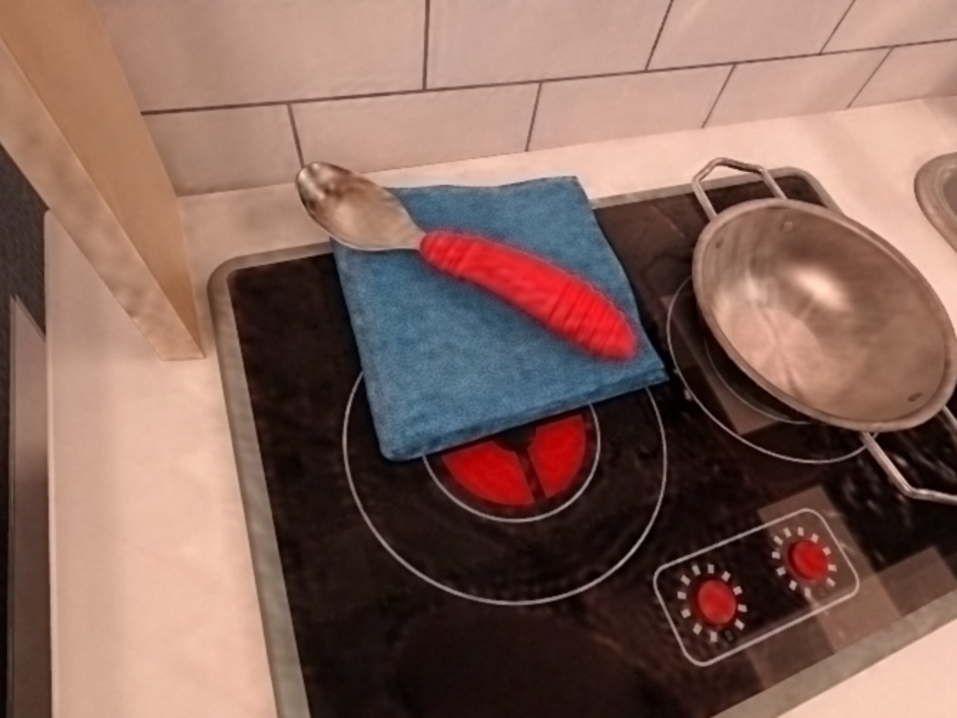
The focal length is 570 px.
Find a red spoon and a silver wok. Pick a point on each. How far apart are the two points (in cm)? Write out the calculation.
Red spoon: pixel (593, 320), depth ≈ 19.0 cm
Silver wok: pixel (805, 275), depth ≈ 23.5 cm
Offset in the image plane ≈ 9.6 cm
Depth offset = 23.5 - 19.0 = 4.5 cm
Distance = √(offset in the image plane² + depth offset²) = √(9.6² + 4.5²) = 10.6 cm
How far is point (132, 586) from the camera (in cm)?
15.3
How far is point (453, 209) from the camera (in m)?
0.221
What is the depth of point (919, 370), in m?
0.203
